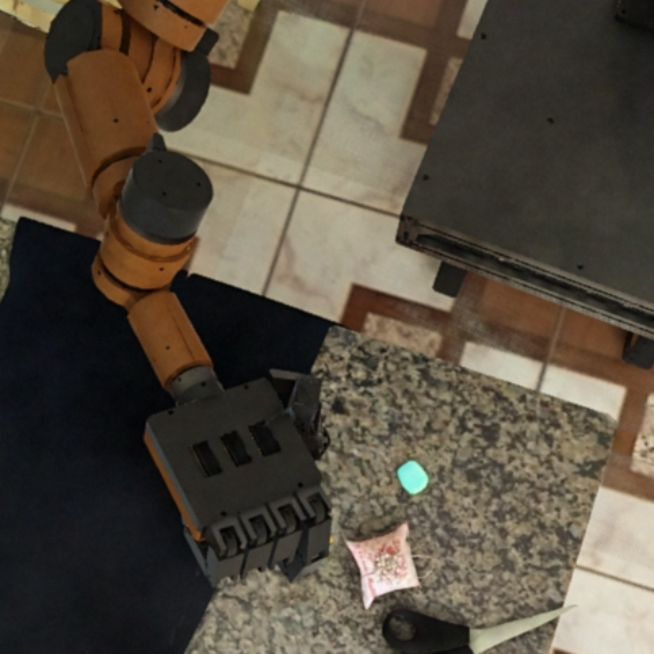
Out of the surface at <628, 324> and the pink pincushion @ <397, 562>, closest to the camera is the pink pincushion @ <397, 562>.
Weighing the surface at <622, 3> against the surface at <45, 374> for camera distance, the nearer is the surface at <45, 374>.
The picture puts the black-handled scissors @ <473, 641> at a depth of 129 cm.
distance from the black-handled scissors @ <473, 641> to the pink pincushion @ <397, 562> is roughly 11 cm
From the look of it, the surface at <202, 379> is 118 cm from the camera.
The vector from the surface at <622, 3> to the surface at <492, 505> has a length of 96 cm.
In the real scene, the surface at <202, 379> and the surface at <72, 624> are separated by 31 cm, point to point.
